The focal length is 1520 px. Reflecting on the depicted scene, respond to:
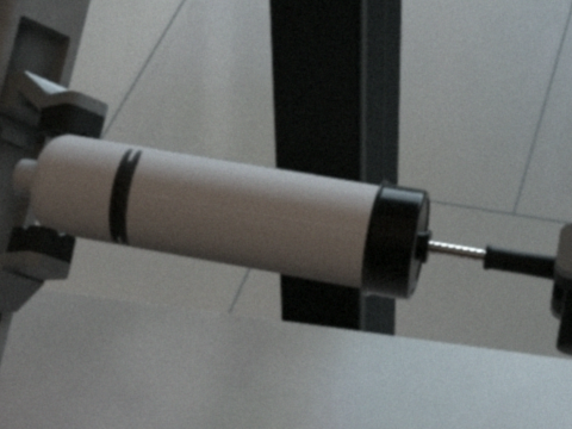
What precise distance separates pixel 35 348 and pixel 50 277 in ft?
1.052

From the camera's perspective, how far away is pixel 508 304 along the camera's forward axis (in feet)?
6.662

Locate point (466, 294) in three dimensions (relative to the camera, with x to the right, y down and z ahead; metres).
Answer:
(0.244, 0.109, 2.049)

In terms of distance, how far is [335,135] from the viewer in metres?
0.901

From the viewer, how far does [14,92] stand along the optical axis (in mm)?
557

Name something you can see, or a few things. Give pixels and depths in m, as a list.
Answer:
- white air pump [343, 216]: 0.494 m

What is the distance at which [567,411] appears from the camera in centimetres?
78.7

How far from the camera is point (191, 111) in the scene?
243.4cm

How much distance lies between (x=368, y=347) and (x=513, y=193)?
1.433 metres

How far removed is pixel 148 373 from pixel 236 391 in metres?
0.050

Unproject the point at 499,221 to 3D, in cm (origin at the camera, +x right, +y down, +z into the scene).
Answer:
(30.8, 0.9, 217.9)

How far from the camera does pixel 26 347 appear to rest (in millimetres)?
840

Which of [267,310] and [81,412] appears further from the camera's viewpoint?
[267,310]

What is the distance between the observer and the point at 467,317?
201.1cm

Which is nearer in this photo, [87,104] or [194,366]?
[87,104]

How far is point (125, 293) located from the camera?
207.1 cm

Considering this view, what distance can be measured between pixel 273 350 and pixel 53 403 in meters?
0.122
